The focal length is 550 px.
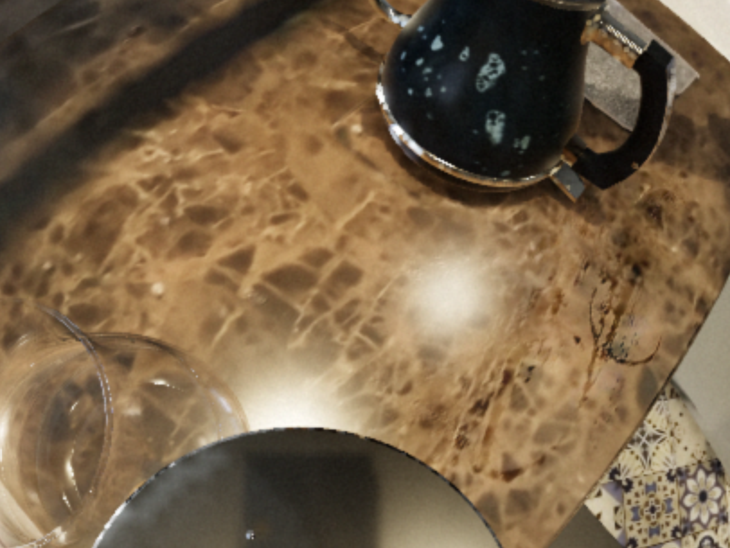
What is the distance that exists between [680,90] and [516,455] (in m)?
0.423

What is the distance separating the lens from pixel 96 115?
40.3 centimetres

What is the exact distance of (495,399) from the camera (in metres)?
0.351

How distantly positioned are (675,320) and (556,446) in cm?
15.3

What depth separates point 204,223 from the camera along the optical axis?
374mm

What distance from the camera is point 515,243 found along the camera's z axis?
0.399m

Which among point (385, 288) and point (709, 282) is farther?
point (709, 282)

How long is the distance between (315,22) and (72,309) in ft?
1.064

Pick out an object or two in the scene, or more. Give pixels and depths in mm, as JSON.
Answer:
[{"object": "black kettle", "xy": [489, 126], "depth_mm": 341}]

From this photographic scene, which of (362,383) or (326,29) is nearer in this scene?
(362,383)

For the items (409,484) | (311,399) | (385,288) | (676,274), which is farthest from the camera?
(676,274)

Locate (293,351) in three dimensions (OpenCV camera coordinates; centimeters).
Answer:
(-4.5, 4.9, 34.7)

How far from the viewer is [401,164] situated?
0.413m

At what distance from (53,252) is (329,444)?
32.9cm

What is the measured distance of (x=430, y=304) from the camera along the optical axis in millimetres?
371

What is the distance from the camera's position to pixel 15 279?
1.119 ft

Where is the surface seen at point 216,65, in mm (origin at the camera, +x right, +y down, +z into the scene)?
(-120, -180, 434)

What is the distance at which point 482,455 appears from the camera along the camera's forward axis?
33.6 centimetres
